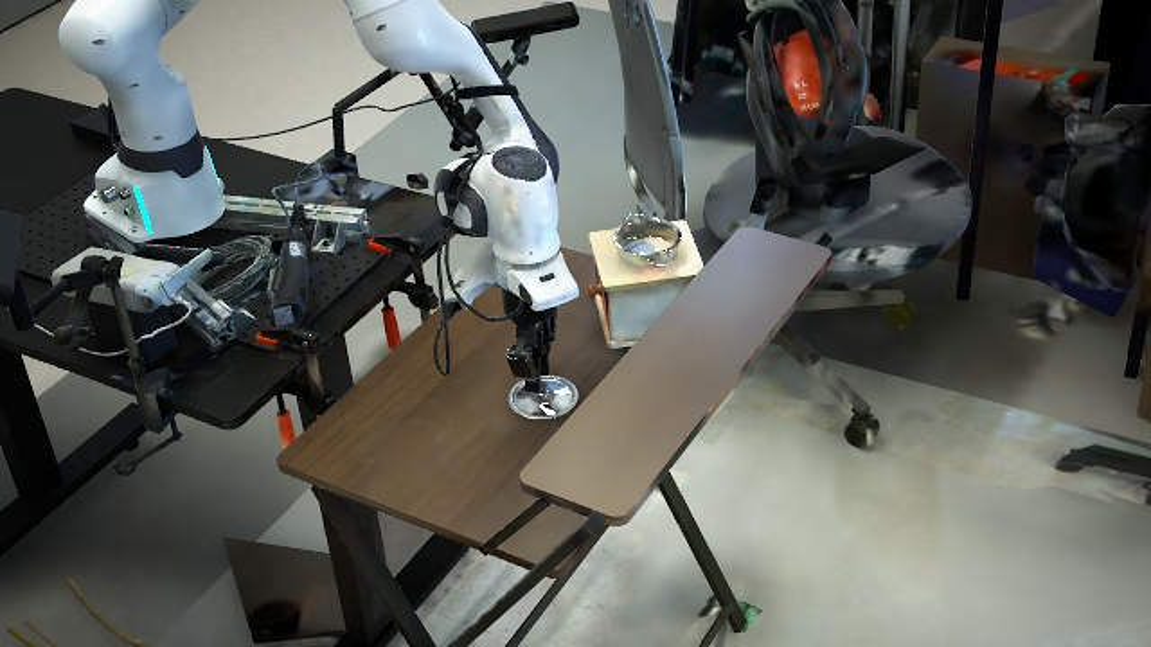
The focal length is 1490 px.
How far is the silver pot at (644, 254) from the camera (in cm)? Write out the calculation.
Real span ≈ 10.0 cm
Opposite edges: (613, 234), (677, 250)
Apparent span = √((677 − 613)² + (250 − 234)²) = 66 px
Depth = focal length × real span / apparent span = 1490 × 10.0 / 66 = 225.8 cm
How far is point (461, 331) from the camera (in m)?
2.237
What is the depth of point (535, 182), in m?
1.857
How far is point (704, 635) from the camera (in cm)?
266.9
